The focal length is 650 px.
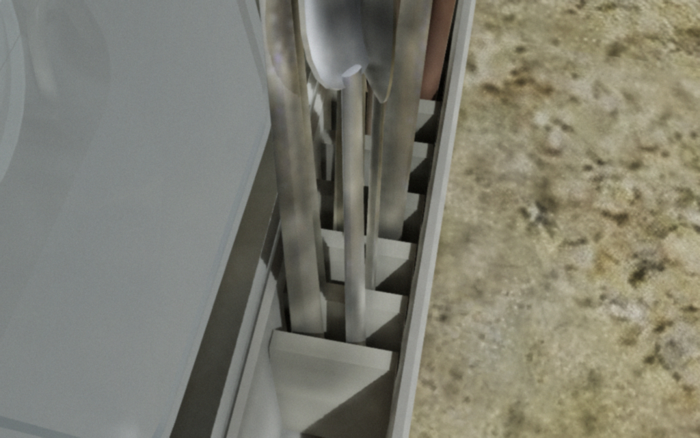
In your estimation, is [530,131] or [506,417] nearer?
[506,417]

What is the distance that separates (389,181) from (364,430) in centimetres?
7.6

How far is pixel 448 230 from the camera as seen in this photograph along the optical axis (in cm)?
27.6

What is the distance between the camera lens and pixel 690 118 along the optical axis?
0.959ft

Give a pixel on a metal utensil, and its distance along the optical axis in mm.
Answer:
[280, 115], 138 mm

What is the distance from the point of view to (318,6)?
4.77 inches

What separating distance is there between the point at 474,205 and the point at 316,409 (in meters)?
0.125

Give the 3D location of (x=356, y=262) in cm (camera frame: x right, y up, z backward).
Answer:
(0.2, -1.1, -16.2)

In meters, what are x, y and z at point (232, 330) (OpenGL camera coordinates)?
(-0.044, -0.041, -0.243)

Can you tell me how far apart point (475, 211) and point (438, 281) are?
1.41 inches

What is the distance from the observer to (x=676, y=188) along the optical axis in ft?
0.913

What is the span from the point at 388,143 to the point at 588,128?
15.6 centimetres

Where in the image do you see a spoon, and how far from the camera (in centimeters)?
[344, 57], 13.0 centimeters

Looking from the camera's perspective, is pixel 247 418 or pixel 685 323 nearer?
pixel 247 418

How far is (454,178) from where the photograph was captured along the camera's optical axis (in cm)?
28.6

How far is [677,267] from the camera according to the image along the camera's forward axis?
26.4cm

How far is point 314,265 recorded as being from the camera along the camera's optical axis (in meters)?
0.170

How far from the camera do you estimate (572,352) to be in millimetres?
252

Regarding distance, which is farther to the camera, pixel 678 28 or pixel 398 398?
pixel 678 28
